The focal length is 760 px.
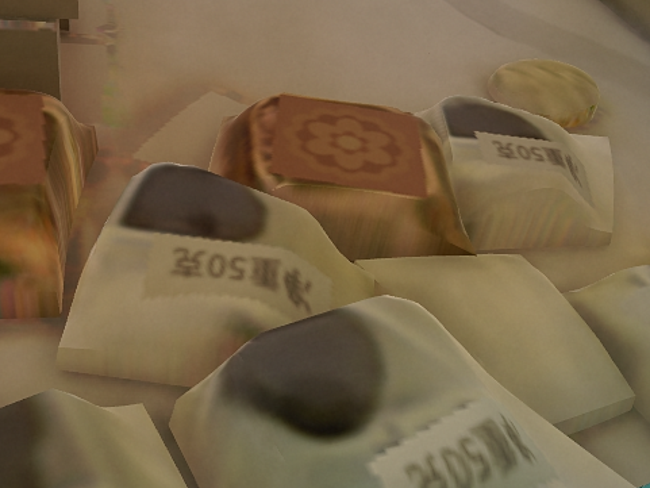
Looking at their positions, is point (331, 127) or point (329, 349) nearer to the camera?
point (329, 349)

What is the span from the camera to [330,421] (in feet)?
0.67

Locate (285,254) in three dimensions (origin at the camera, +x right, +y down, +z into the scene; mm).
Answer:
(-14, 4, 264)

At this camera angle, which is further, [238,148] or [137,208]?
[238,148]

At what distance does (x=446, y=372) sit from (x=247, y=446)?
0.209 ft

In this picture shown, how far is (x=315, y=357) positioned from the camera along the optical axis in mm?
220

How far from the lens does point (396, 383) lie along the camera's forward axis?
8.56 inches

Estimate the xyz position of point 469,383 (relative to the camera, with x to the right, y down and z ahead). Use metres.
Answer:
(0.043, 0.041, 0.223)

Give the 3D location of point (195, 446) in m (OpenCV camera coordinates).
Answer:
(-0.038, 0.060, 0.221)

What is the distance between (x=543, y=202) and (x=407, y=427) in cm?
16.1

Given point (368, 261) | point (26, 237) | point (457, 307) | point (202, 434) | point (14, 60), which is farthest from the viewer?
point (14, 60)

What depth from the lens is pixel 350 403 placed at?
0.685 ft

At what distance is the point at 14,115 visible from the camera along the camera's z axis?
0.29 meters

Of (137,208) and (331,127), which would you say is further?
(331,127)

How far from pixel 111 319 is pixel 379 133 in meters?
0.15

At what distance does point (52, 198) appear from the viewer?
0.27 meters

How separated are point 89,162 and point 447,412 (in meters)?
0.20

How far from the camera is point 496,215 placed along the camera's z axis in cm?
32.8

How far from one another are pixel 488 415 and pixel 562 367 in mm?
66

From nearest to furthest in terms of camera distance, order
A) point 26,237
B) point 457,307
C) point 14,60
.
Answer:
point 26,237 < point 457,307 < point 14,60

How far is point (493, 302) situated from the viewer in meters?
0.28

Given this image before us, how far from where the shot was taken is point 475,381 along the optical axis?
0.23 meters
